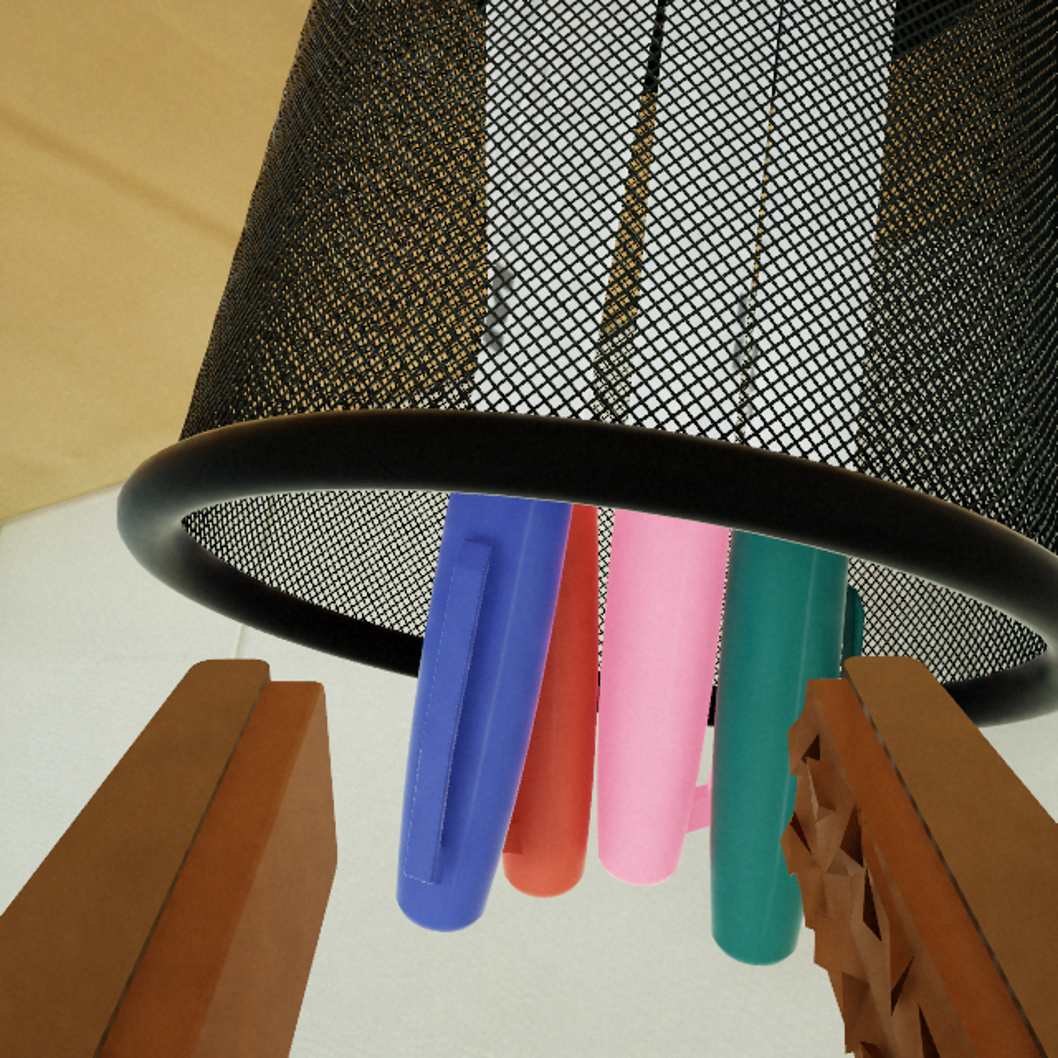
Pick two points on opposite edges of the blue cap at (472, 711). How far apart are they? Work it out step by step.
Actual size ≈ 1.3 cm
Edges: (415, 701), (533, 722)
Size in pixels = √((533 − 415)² + (722 − 701)²) = 120 px
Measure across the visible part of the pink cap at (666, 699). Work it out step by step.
Actual size ≈ 1.3 cm
Edges: (600, 695), (708, 702)
Size in pixels = √((708 − 600)² + (702 − 695)²) = 108 px
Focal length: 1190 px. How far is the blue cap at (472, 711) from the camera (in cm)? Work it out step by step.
Depth = focal length × actual size ÷ size in pixels = 1190 × 1.3 ÷ 120 = 12.9 cm
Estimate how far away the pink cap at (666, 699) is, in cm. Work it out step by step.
Depth = focal length × actual size ÷ size in pixels = 1190 × 1.3 ÷ 108 = 14.3 cm
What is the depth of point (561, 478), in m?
0.072
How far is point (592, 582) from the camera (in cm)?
14.1
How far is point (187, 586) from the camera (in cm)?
12.0
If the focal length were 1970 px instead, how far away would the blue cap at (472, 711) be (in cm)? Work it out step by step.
Depth = focal length × actual size ÷ size in pixels = 1970 × 1.3 ÷ 120 = 21.3 cm
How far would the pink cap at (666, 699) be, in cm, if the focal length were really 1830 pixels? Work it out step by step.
Depth = focal length × actual size ÷ size in pixels = 1830 × 1.3 ÷ 108 = 22.0 cm
